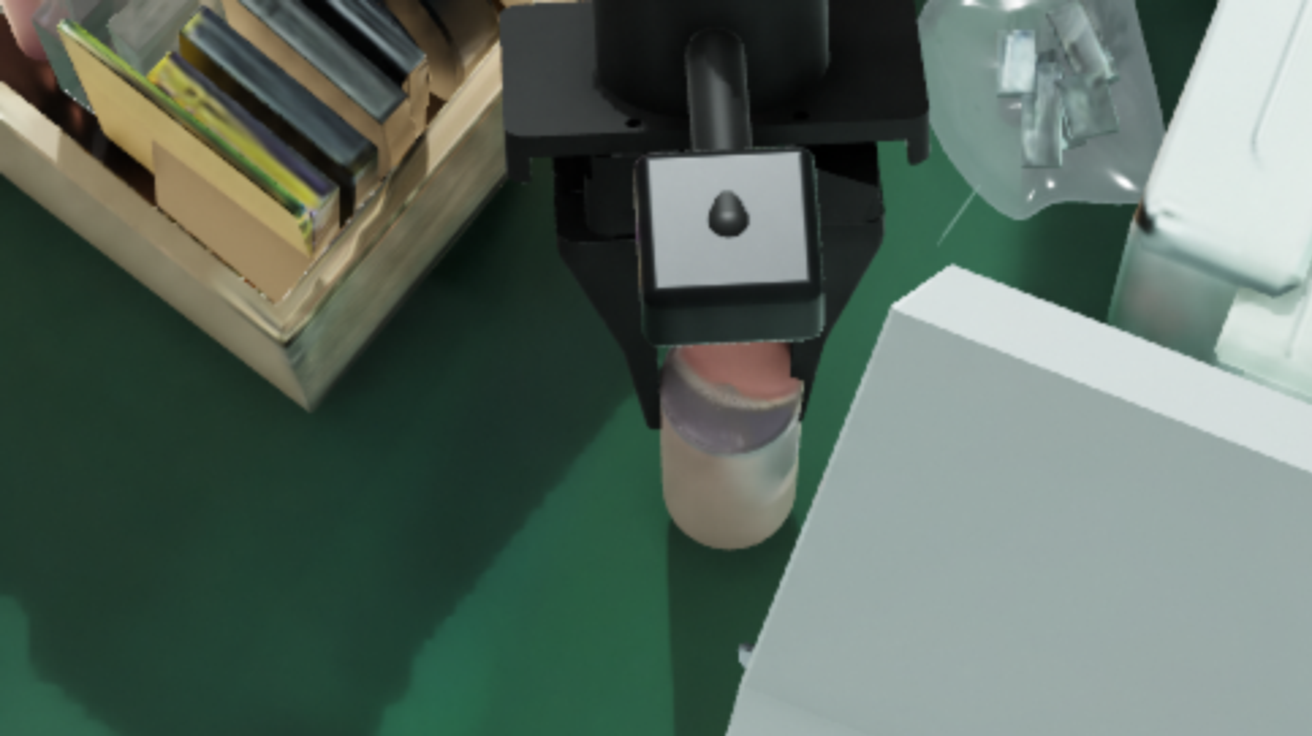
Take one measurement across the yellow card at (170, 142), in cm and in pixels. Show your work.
True size ≈ 8.0 cm
Edge pixels: (73, 65), (311, 254)
Apparent size = √((311 - 73)² + (254 - 65)²) = 304 px
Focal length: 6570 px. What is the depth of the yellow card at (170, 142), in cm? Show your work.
Distance from the camera = focal length × true size / apparent size = 6570 × 8.0 / 304 = 172.9 cm
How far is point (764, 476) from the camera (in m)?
1.665
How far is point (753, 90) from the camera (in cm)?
156.7
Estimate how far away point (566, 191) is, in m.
1.595
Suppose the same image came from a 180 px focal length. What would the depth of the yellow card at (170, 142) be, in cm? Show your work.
Distance from the camera = focal length × true size / apparent size = 180 × 8.0 / 304 = 4.7 cm
